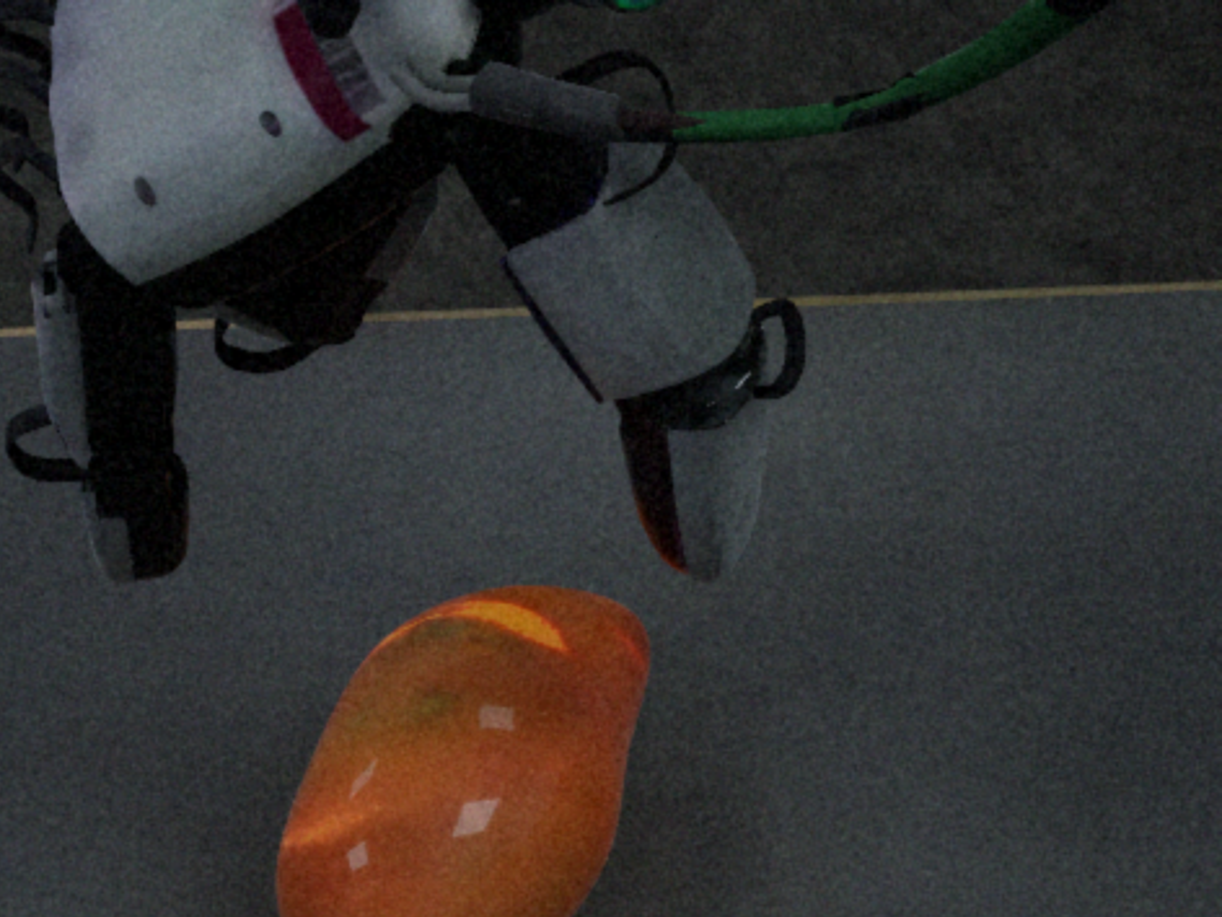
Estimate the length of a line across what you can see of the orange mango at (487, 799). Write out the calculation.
True size ≈ 6.5 cm
Edge pixels: (318, 743), (613, 841)
Apparent size = √((613 - 318)² + (841 - 743)²) = 311 px
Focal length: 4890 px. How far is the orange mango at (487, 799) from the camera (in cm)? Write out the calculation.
Depth = focal length · true size / apparent size = 4890 · 6.5 / 311 = 102.2 cm
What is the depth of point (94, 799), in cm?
108.4
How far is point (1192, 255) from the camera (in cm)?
262.9
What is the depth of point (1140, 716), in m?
1.114
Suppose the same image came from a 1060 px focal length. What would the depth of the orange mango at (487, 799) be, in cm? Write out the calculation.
Depth = focal length · true size / apparent size = 1060 · 6.5 / 311 = 22.2 cm
